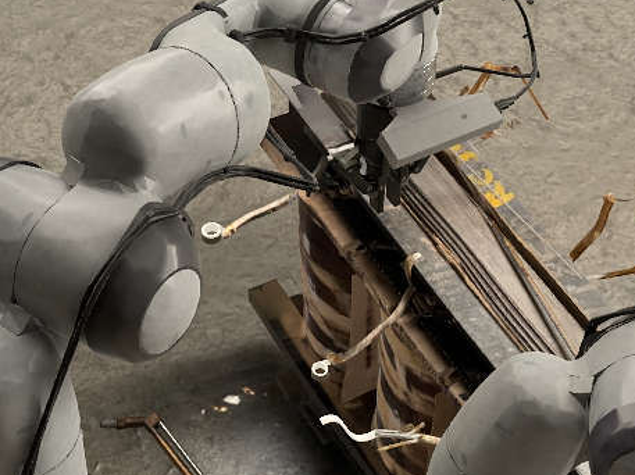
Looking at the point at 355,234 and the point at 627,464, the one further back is the point at 355,234.
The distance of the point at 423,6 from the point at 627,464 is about forty-five centimetres.
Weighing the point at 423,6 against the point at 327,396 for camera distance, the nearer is the point at 423,6.
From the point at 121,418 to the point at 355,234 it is fifty-nine centimetres.
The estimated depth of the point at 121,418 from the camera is two hundred centimetres.
